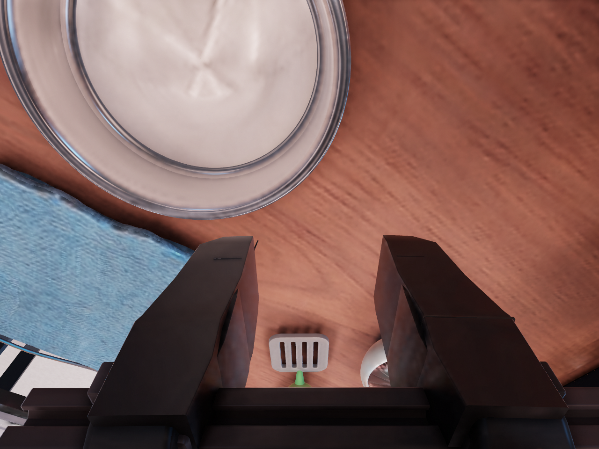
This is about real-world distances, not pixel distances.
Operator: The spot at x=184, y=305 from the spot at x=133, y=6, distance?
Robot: about 10.5 cm
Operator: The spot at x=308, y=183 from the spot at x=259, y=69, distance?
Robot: about 4.9 cm
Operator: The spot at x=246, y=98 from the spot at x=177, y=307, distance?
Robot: about 9.1 cm
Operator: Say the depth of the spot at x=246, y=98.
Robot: about 13.4 cm
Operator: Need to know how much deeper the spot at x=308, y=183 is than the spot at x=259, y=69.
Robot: about 2.6 cm
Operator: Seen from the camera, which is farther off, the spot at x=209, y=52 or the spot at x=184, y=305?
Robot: the spot at x=209, y=52
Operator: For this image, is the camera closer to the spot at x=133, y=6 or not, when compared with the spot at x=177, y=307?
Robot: nope
